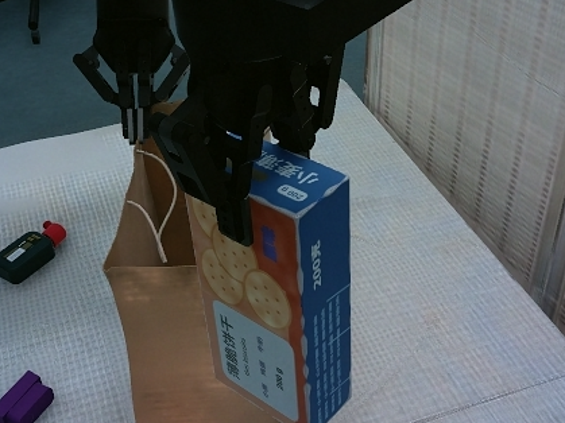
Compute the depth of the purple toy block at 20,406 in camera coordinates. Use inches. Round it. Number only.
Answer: 35
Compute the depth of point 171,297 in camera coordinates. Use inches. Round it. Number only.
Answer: 28
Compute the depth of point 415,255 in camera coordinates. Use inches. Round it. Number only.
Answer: 43
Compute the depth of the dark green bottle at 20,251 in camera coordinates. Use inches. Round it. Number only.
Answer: 43
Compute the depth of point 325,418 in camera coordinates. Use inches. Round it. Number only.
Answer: 22
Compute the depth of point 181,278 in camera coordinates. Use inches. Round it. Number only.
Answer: 28
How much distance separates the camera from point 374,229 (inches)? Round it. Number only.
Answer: 45
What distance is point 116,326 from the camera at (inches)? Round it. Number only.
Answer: 40
